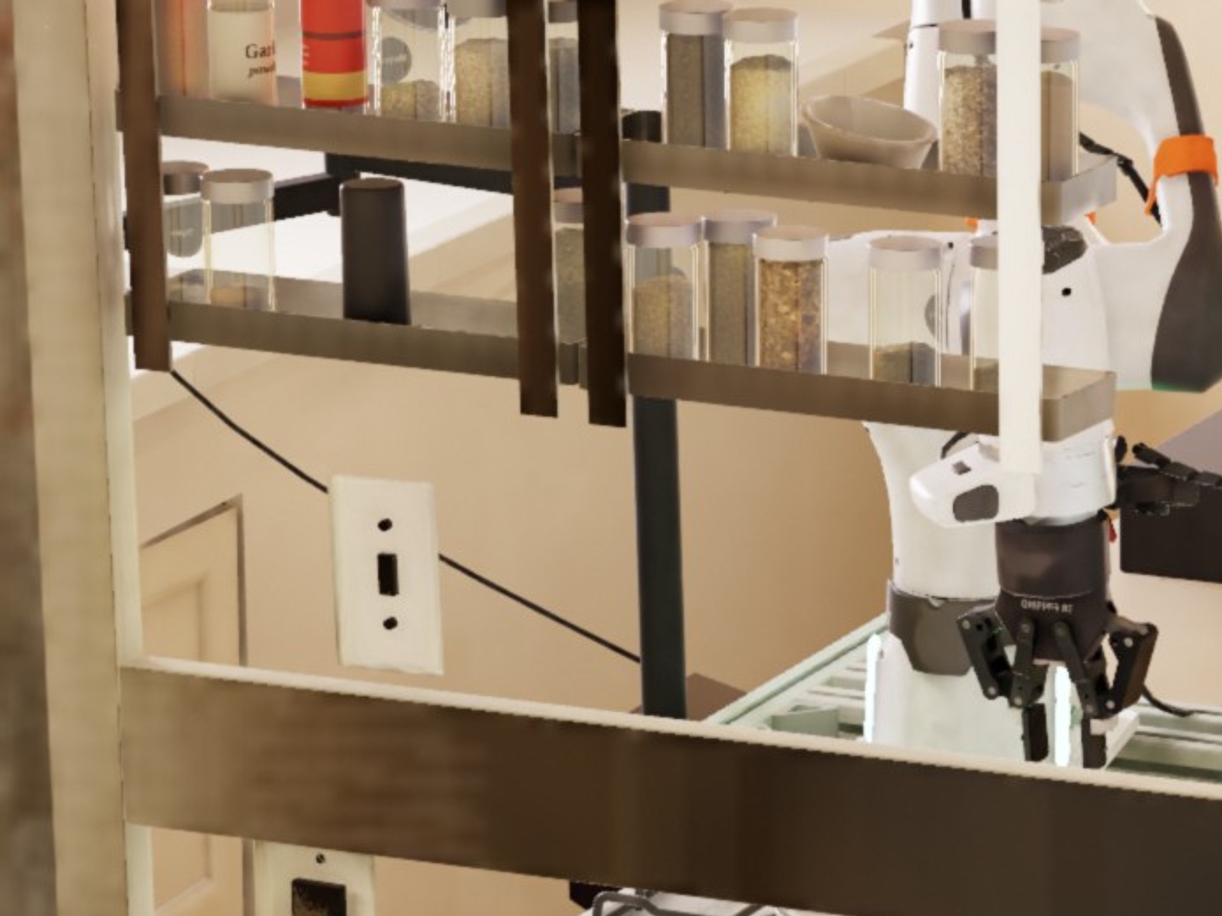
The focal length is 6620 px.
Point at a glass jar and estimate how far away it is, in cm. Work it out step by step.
Pixel: (252, 280)
Edge pixels: (237, 204), (241, 307)
Span in the image = sqrt((241 - 237)^2 + (307 - 204)^2) = 103 px
True span ≈ 6.2 cm
Distance = focal length * true span / span in the image = 6620 * 6.2 / 103 = 398.5 cm
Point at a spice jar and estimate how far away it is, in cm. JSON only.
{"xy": [904, 357], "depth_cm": 375.9}
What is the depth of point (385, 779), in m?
3.957
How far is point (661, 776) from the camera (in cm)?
387.4
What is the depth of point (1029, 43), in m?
3.661
